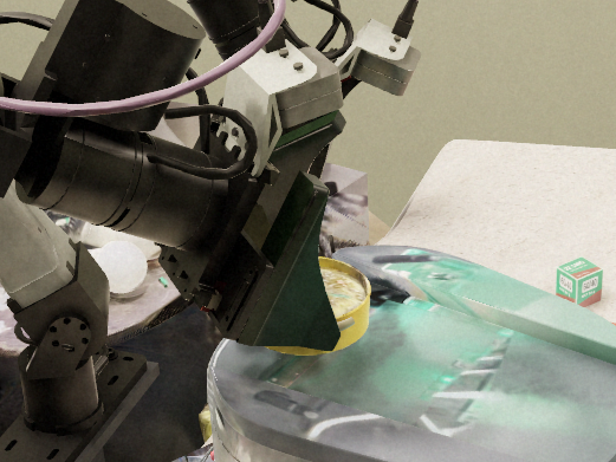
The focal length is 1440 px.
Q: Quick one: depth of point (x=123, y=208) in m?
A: 0.780
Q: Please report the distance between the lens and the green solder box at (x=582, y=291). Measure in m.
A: 1.383
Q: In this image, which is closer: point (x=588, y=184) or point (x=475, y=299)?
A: point (x=475, y=299)
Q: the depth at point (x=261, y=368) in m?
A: 0.911
